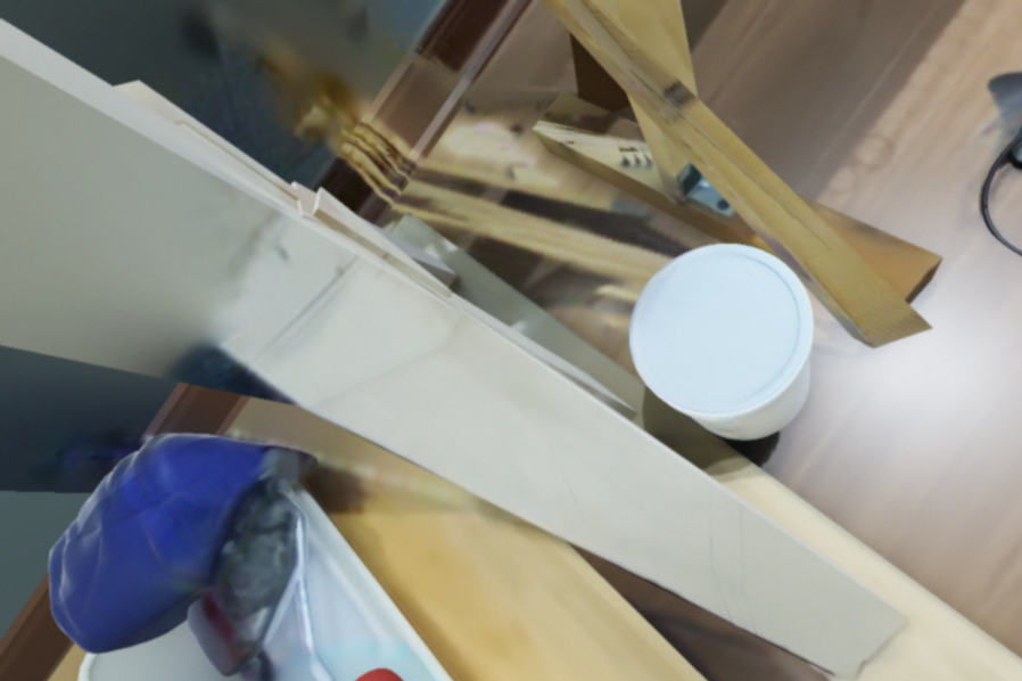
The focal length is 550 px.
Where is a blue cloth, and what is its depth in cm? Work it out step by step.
Location: (130, 589)
Endpoints: (70, 639), (238, 439)
Size in the image = √((238 - 70)² + (639 - 439)²) = 261 px
Physical size ≈ 13.0 cm
Distance = focal length · physical size / size in the image = 550 · 13.0 / 261 = 27.4 cm
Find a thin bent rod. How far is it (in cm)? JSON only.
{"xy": [322, 670], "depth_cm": 25.7}
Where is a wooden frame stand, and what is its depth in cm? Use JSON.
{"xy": [683, 183], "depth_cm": 45.0}
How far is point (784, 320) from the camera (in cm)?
31.6
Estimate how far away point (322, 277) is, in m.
0.170
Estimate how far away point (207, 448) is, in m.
0.274
